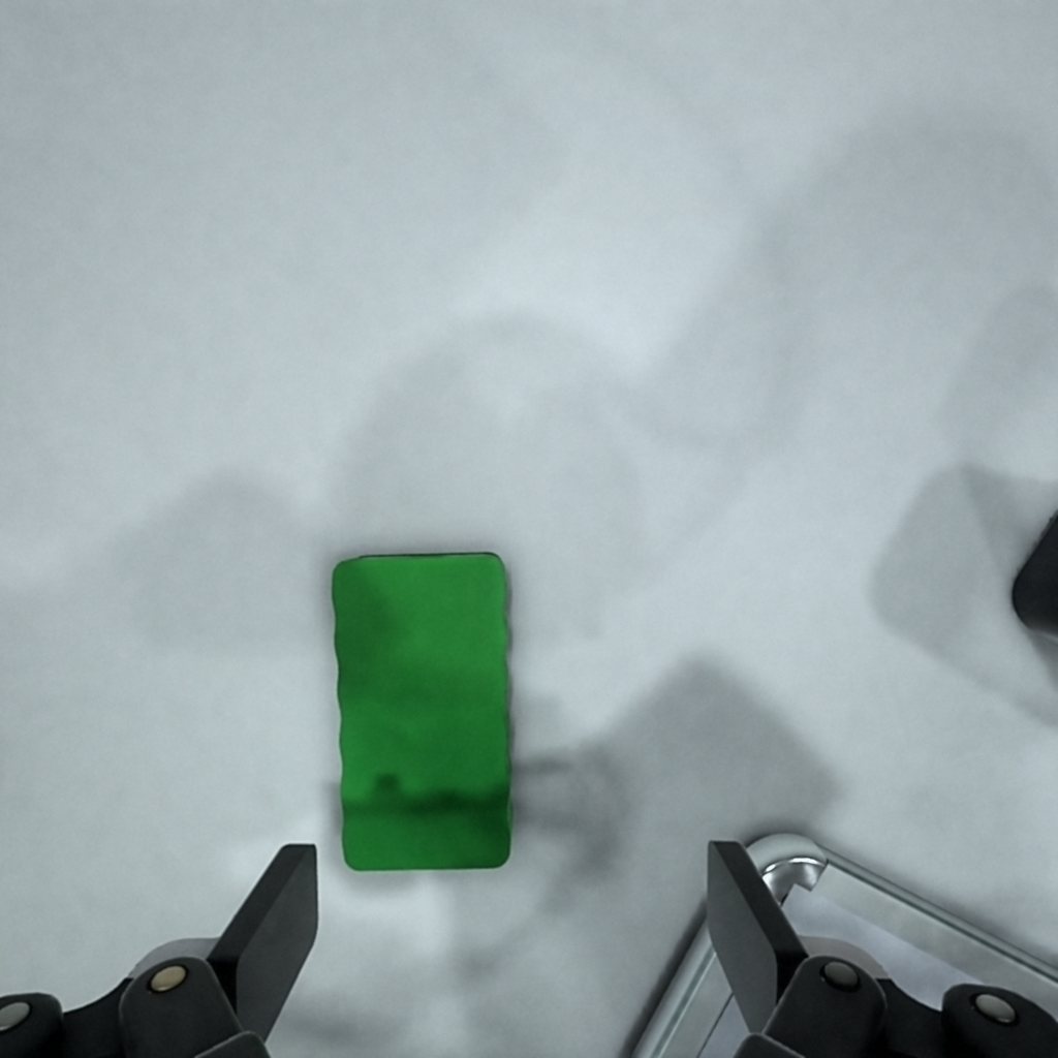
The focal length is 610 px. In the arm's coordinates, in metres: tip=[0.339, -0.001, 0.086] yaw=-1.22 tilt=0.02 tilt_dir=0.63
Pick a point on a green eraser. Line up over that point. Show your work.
Green eraser: pixel (432, 723)
Spot straight below the gripper: (519, 742)
Gap right in the image ≈ -0.028 m
Gap up in the image ≈ 0.013 m
Image right, in the arm's axes = (cos(yaw), sin(yaw)) = (cos(-1.22), sin(-1.22)) = (0.344, -0.939)
Image up, in the arm's axes = (-sin(yaw), cos(yaw)) = (0.939, 0.344)
Move = gap right × image right + gap up × image up = -0.028 × (0.344, -0.939) + 0.013 × (0.939, 0.344) = (0.003, 0.031) m
Goal = tip + move = (0.339, -0.001) + (0.003, 0.031) = (0.342, 0.030) m
Distance to move = √(0.003² + 0.031²) = 0.031 m
Already lined up (within 0.02 m)? 0.031 ≥ 0.02, so no
